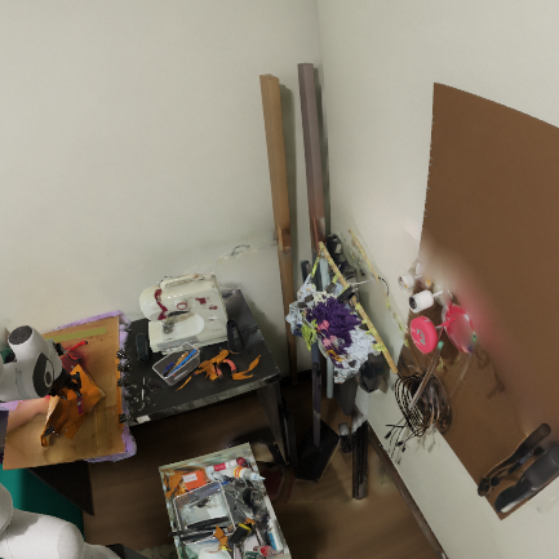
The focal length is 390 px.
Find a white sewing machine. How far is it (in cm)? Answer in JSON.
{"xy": [205, 331], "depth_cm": 128.5}
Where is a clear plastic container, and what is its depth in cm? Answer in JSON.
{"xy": [189, 365], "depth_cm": 122.6}
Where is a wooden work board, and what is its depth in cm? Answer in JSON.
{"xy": [100, 439], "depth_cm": 103.0}
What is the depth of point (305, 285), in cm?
132.8
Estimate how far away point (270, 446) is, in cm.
174.6
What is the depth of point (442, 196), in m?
0.80
